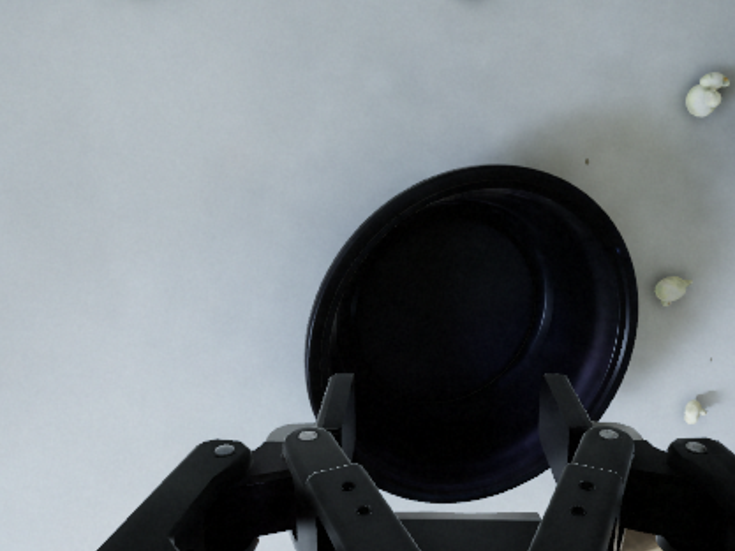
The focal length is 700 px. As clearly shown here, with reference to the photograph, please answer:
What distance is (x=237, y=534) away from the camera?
0.160m

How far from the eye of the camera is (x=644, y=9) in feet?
1.242

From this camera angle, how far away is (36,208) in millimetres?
326

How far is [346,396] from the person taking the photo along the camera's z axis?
0.191m

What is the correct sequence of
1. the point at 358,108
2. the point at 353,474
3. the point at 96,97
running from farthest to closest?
the point at 358,108, the point at 96,97, the point at 353,474

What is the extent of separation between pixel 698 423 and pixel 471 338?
0.671ft

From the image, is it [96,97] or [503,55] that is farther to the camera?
[503,55]

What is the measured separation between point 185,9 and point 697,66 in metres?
0.284

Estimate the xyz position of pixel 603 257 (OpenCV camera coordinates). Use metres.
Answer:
(0.124, -0.009, 0.359)

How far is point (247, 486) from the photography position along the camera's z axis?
0.157 metres

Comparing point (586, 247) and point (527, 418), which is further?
point (527, 418)

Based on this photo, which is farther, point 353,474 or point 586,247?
point 586,247

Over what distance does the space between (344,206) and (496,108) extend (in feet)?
0.319

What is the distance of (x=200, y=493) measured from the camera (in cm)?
14.3

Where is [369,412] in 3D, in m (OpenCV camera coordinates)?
(0.001, 0.076, 0.382)

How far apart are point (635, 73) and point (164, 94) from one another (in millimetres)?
253

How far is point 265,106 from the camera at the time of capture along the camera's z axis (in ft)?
1.115

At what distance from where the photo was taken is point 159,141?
33.2 cm

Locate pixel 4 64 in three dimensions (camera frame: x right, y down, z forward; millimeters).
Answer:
(-152, -89, 307)

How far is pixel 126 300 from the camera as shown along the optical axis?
0.348 metres

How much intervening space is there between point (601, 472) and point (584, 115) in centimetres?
29.1

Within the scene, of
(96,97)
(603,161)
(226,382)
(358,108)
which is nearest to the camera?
(96,97)

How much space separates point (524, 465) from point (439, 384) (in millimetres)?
66
